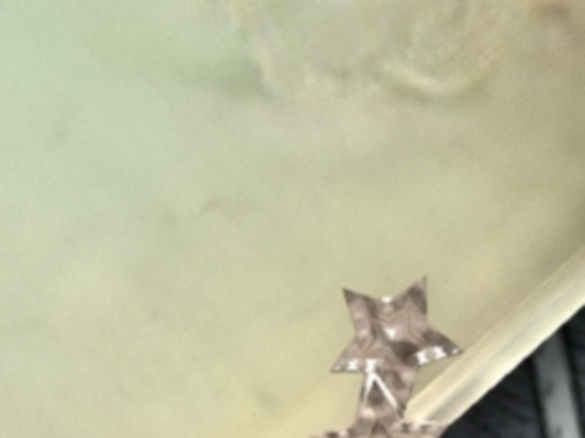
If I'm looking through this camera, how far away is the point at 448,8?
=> 21.8 centimetres
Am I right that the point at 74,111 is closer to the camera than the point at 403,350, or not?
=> Nope
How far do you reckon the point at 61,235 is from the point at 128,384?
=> 2.5 centimetres
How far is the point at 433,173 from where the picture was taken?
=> 21.8 centimetres
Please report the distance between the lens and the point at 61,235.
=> 22.2 centimetres
